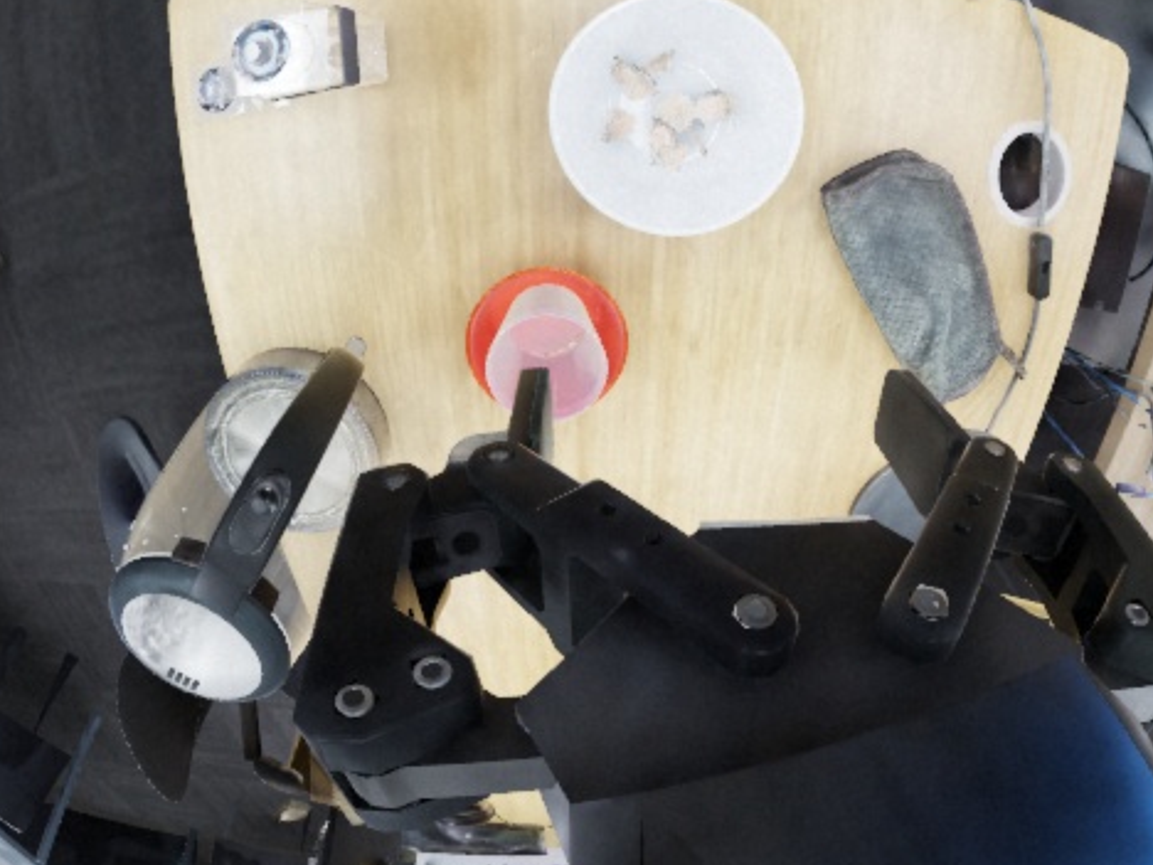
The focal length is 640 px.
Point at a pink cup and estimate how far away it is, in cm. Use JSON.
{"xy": [528, 341], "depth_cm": 45.9}
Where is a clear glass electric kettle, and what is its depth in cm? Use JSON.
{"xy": [262, 538], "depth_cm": 27.5}
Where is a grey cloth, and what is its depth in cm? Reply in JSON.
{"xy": [895, 262], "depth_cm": 43.6}
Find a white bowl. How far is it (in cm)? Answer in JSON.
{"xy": [627, 176], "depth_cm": 39.0}
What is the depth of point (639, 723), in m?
0.072
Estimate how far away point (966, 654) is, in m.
0.077
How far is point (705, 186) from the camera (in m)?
0.394
